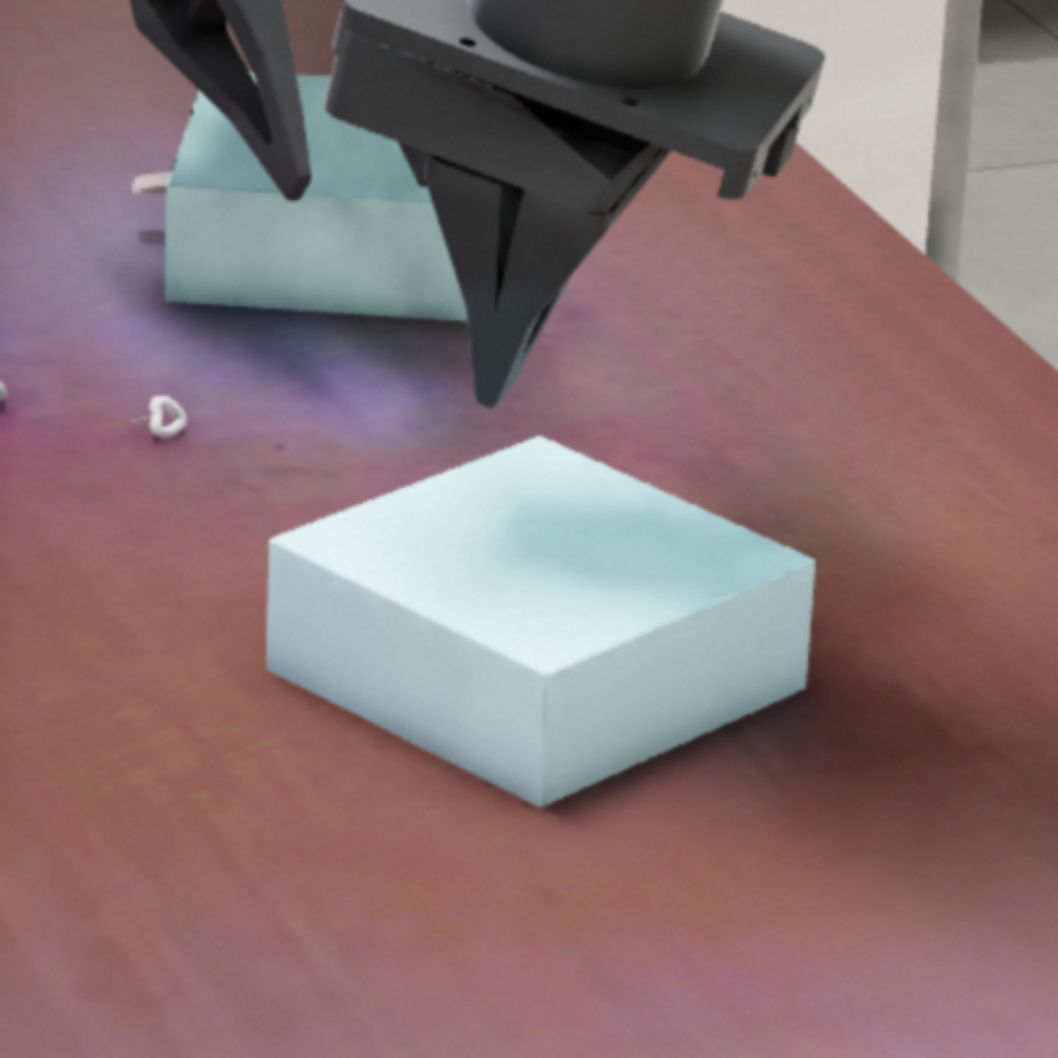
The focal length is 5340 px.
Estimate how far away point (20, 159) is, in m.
1.573
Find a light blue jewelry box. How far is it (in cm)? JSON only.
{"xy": [543, 625], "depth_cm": 123.8}
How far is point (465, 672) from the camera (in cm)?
123.5
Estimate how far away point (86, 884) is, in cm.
118.6
